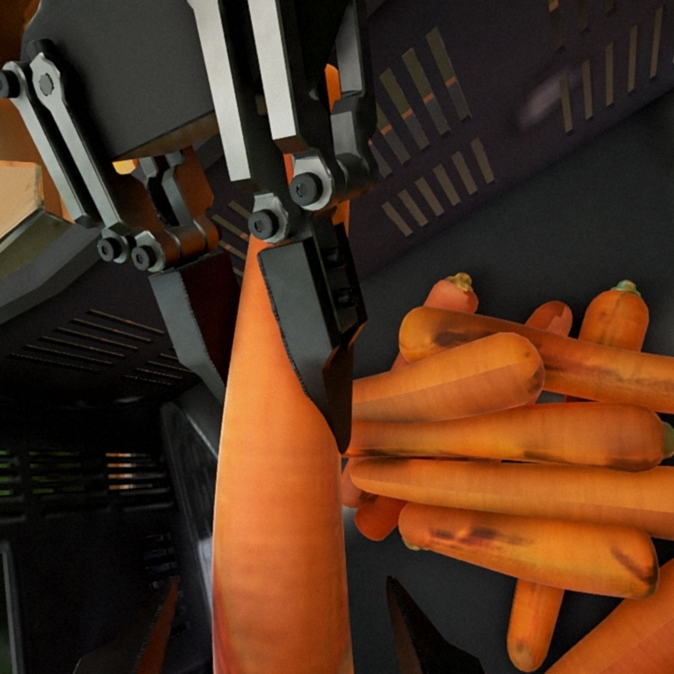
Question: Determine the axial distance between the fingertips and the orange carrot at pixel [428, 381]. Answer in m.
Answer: 0.157 metres forward.

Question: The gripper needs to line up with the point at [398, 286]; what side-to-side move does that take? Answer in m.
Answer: About 0.093 metres to the right.

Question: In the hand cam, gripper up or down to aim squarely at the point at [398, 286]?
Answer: Up, in its own frame.

